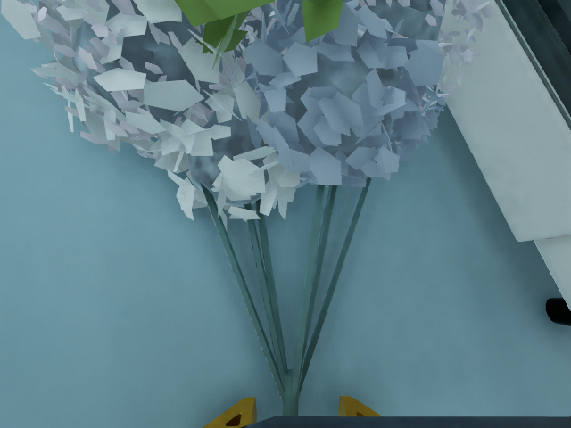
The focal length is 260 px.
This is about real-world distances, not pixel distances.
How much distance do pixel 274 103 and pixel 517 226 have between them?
0.162m

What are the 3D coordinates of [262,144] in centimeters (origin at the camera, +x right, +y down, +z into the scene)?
(-0.7, -2.3, 8.5)

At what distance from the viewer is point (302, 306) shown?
0.298 feet

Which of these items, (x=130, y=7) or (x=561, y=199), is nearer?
(x=130, y=7)

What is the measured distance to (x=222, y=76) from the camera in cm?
8.1

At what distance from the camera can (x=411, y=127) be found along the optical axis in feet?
0.256

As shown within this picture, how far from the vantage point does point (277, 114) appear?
7.4 centimetres

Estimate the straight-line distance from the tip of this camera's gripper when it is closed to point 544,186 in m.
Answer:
0.157

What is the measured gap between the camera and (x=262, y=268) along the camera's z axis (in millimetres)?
97

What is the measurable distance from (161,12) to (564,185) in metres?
0.179

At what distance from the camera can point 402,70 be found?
0.283 ft

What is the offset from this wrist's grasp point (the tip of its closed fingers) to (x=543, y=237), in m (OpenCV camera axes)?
(0.133, -0.061, 0.037)

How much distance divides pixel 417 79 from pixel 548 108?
106mm

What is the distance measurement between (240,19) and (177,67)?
22 millimetres

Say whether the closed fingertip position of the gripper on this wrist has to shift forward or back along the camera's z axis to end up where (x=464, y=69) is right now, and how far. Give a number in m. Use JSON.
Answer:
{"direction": "forward", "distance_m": 0.049}

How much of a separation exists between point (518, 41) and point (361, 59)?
12.1 centimetres

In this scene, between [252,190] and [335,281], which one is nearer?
[252,190]

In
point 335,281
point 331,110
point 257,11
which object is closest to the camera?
point 331,110

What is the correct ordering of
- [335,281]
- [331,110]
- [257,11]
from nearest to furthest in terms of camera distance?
[331,110] < [257,11] < [335,281]

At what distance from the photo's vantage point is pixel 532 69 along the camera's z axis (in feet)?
0.409

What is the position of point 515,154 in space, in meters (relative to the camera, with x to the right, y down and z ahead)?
(0.123, -0.032, 0.140)

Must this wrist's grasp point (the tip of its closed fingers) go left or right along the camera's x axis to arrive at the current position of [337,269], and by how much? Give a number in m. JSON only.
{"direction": "right", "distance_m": 0.018}

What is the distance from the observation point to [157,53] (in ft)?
0.231

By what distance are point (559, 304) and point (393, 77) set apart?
19.0 cm

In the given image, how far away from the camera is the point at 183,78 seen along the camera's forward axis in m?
0.078

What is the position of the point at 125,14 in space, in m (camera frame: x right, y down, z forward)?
(-0.040, -0.049, 0.064)
